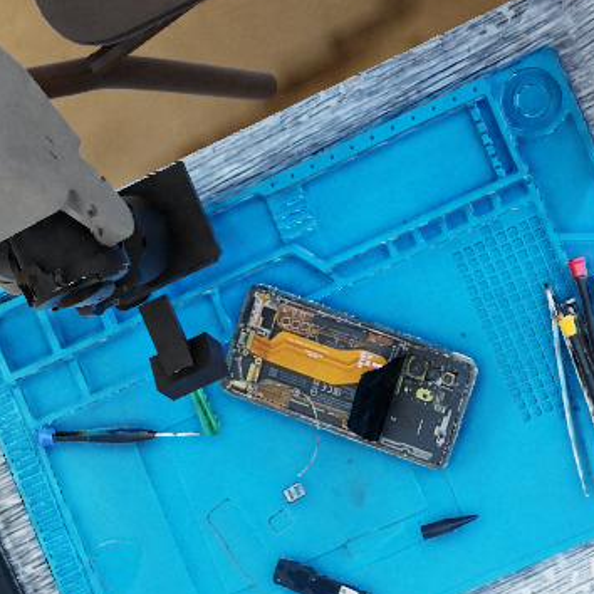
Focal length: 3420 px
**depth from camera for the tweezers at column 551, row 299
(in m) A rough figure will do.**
Approx. 2.2 m.

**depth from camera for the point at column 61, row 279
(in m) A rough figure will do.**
Approx. 2.0 m.

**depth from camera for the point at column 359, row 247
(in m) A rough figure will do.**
Approx. 2.3 m.

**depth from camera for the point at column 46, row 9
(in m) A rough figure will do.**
Approx. 2.6 m.

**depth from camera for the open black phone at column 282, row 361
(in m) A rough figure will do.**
Approx. 2.3 m.

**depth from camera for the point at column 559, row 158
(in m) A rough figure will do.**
Approx. 2.2 m.

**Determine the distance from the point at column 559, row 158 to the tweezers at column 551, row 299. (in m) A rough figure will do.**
Approx. 0.1 m.

